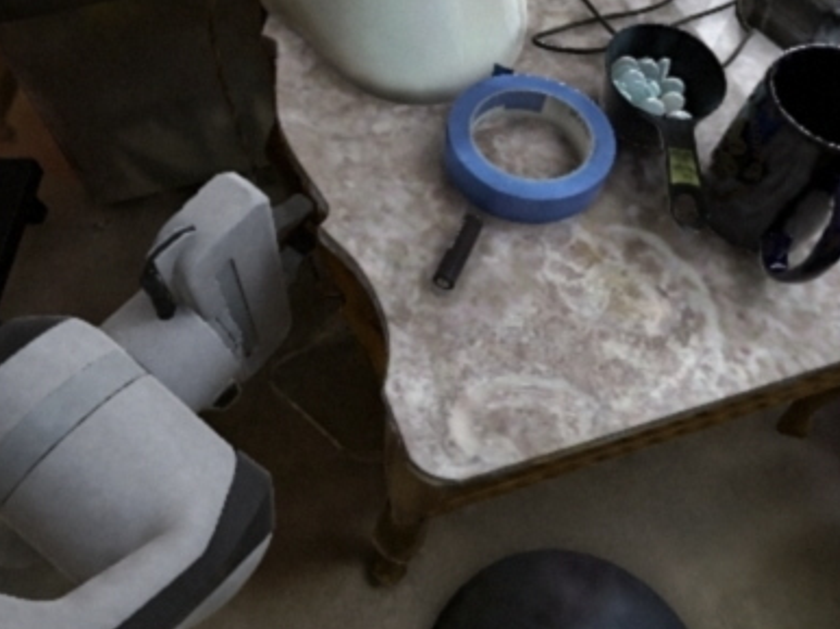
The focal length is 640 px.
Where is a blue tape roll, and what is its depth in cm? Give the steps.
Pixel: (560, 105)
Endpoints: (450, 111), (600, 185)
Span in the image = sqrt((600 - 450)^2 + (185 - 111)^2) = 167 px
Real span ≈ 10.6 cm
Distance from the camera = focal length * real span / span in the image = 640 * 10.6 / 167 = 40.6 cm
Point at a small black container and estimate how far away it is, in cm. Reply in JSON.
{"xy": [677, 153], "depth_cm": 39.1}
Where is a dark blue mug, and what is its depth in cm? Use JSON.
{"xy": [812, 162], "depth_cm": 33.0}
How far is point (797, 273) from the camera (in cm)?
34.7
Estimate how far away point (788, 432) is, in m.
0.90
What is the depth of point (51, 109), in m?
0.87
